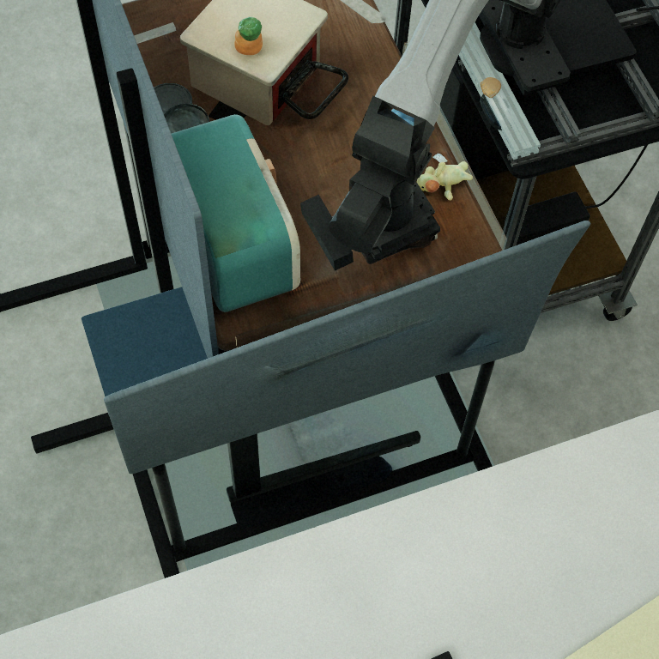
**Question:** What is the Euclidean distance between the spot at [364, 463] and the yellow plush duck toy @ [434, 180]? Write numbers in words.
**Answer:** sixty-nine centimetres

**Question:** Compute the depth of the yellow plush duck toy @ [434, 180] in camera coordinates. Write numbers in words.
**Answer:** one hundred sixty centimetres

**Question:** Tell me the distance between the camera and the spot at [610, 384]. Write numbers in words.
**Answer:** two hundred twenty-three centimetres

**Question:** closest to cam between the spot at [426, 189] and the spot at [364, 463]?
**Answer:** the spot at [426, 189]

